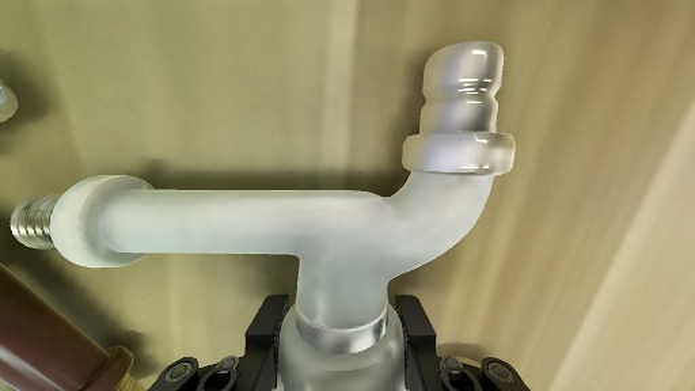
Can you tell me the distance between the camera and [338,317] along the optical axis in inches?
2.11

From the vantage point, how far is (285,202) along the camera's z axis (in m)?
0.06

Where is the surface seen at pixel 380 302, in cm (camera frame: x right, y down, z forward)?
(0.9, 2.7, 5.8)

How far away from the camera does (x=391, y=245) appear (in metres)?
0.05

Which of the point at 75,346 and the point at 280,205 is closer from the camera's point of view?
the point at 280,205

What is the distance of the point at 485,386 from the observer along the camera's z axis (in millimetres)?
51

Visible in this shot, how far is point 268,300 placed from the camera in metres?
0.08

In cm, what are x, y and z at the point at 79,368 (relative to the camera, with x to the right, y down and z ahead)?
(-8.9, 5.7, 7.5)

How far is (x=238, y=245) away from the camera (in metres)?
0.06

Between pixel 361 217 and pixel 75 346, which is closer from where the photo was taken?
pixel 361 217

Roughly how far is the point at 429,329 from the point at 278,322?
0.04m

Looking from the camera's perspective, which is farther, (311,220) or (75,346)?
(75,346)

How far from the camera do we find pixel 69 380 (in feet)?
0.24

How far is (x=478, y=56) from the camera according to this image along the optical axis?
0.05 metres

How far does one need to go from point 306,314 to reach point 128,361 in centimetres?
8.4

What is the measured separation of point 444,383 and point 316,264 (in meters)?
0.04

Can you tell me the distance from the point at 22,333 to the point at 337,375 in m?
0.10
